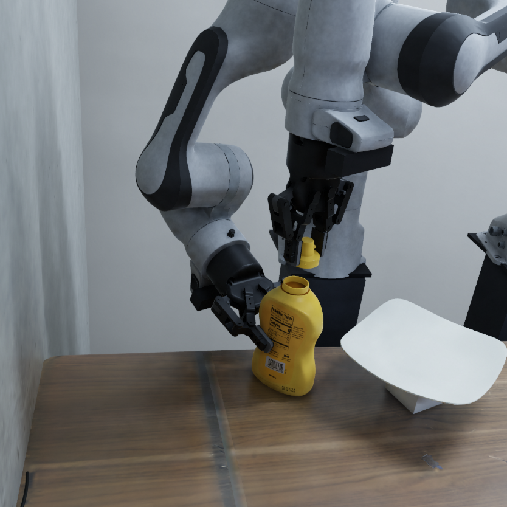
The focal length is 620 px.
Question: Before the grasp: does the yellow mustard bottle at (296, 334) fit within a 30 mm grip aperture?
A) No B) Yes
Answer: A) No

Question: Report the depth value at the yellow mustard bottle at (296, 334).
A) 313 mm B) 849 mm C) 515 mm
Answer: B) 849 mm

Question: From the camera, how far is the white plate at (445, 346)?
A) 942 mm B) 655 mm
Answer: A) 942 mm

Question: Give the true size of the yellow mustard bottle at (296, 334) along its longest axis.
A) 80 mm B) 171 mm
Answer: B) 171 mm

